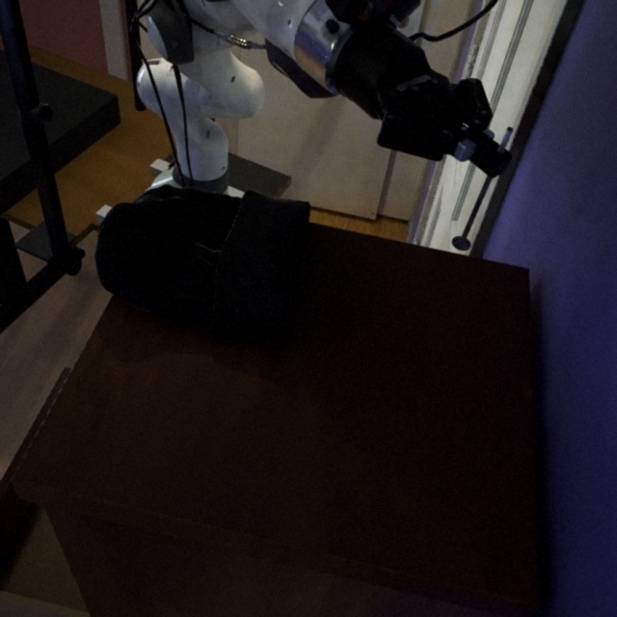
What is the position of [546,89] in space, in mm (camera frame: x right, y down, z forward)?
(318, -293, 918)

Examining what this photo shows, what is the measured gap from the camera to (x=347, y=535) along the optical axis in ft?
1.748

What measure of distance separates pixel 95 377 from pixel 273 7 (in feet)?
1.266

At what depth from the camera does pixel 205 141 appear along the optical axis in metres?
1.451

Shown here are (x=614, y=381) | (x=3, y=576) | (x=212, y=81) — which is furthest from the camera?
(x=212, y=81)

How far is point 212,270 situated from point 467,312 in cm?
26.1

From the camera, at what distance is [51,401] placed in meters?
1.033

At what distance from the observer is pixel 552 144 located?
825mm

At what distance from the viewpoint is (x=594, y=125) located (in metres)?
0.675

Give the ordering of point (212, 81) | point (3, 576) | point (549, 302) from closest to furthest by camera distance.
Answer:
point (549, 302) < point (3, 576) < point (212, 81)

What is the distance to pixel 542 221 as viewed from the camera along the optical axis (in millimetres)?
796

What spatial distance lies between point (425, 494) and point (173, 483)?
20.5cm

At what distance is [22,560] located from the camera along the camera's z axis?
3.225 feet

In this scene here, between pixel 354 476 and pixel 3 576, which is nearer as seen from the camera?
pixel 354 476

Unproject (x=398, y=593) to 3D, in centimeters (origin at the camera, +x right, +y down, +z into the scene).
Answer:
(7.2, 22.8, 54.8)

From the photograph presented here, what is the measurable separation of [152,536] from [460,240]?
0.387m

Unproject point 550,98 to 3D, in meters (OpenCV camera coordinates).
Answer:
(0.313, -0.271, 0.887)

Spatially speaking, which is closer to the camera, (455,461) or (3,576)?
(455,461)

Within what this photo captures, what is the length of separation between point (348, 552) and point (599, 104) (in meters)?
0.487

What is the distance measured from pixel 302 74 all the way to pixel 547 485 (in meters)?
0.474

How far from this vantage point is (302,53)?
2.140ft

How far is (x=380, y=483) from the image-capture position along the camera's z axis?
565 millimetres

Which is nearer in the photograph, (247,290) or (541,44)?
(247,290)
